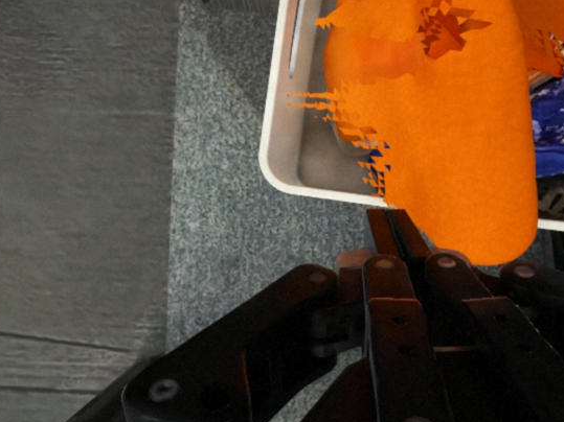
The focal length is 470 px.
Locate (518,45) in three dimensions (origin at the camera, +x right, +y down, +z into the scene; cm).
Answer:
(12.4, -8.7, 23.9)

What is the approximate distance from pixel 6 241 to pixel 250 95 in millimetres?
695

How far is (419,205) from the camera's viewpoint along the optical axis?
0.992 feet

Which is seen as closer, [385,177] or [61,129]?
[385,177]

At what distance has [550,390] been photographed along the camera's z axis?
0.253 ft

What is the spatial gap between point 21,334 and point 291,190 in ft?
3.605

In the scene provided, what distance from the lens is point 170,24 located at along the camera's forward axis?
3.852 feet

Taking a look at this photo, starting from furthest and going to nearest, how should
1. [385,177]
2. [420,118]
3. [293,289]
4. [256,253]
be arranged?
[256,253]
[385,177]
[420,118]
[293,289]

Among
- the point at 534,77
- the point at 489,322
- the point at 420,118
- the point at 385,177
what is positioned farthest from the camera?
the point at 534,77

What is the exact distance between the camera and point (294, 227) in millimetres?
1151

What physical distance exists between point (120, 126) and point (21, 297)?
48.0 centimetres

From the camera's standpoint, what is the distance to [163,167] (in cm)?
117.2

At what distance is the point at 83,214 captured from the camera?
3.866 feet

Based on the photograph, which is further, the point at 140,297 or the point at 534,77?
the point at 140,297

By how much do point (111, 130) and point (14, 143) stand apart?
0.240 metres

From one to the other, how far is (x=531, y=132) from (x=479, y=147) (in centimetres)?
3.0

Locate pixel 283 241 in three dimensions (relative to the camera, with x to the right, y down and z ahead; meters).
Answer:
(0.003, 0.075, 1.152)

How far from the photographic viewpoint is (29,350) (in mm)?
1180

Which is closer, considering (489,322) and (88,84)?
(489,322)

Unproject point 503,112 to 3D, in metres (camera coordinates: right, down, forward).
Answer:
(0.120, -0.054, 0.250)

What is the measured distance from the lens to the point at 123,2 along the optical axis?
1.179 m

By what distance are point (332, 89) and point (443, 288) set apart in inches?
11.96

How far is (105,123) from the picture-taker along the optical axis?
1.178 meters
